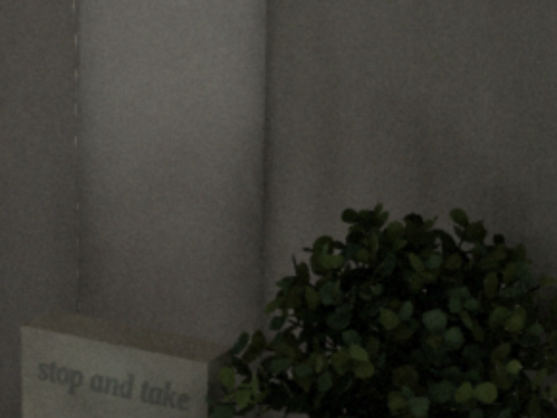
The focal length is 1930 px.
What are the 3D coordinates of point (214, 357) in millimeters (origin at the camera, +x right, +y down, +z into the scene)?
(-43, 99, 1294)

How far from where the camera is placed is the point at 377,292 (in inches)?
47.83

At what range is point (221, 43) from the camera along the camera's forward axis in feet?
5.411

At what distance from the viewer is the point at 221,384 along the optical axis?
130.7 centimetres

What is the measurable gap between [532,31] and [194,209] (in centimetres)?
46.4

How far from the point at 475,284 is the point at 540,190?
11.0cm

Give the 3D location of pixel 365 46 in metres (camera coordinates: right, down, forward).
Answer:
(0.069, -0.128, 1.513)

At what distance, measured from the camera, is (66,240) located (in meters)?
1.607

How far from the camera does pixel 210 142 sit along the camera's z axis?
1670mm

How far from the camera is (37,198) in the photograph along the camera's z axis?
158.4 centimetres

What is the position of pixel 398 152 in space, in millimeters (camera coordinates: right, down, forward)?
(93, -44, 1486)

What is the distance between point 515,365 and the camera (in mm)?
1183

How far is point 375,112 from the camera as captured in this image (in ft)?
4.958

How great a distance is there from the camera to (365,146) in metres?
1.531
